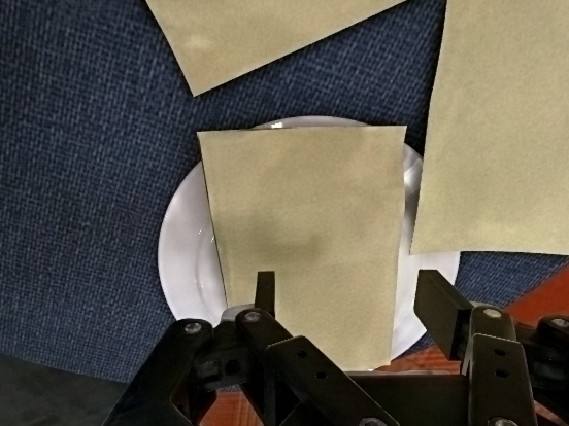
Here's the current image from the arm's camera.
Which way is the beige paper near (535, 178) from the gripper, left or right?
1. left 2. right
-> 2. right
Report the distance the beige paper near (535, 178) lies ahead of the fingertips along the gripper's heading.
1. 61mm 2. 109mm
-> 1. 61mm
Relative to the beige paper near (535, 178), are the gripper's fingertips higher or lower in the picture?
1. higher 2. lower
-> 2. lower
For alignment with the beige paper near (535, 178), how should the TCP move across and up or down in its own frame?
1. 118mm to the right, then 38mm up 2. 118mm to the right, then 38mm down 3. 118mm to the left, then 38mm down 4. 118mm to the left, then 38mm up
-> 1. 118mm to the right, then 38mm up
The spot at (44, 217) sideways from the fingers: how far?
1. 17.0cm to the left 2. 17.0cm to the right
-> 1. 17.0cm to the left
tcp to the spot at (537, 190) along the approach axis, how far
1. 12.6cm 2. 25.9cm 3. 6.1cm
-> 3. 6.1cm
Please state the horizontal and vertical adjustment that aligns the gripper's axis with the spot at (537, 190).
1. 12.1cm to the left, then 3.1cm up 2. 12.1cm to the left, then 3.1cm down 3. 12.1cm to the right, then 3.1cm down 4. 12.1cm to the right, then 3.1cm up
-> 4. 12.1cm to the right, then 3.1cm up
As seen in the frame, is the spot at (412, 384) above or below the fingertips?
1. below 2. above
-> 1. below
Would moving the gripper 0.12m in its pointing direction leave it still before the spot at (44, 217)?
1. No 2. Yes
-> 1. No
